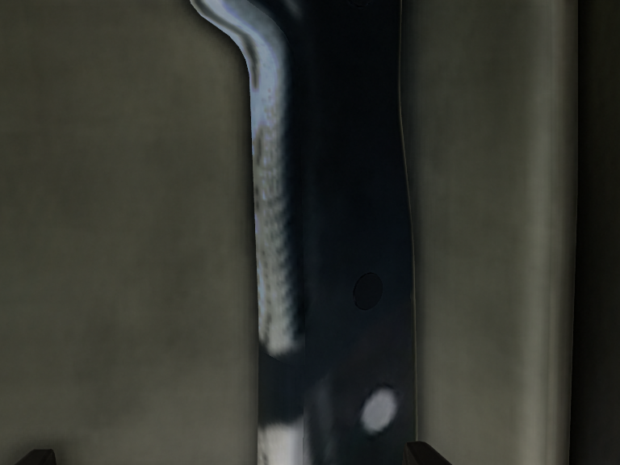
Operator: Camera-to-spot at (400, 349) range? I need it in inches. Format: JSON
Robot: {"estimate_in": 5.4}
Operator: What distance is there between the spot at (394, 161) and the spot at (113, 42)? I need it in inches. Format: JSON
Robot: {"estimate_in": 1.9}
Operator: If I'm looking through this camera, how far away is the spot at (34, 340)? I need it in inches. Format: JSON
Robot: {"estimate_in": 4.4}
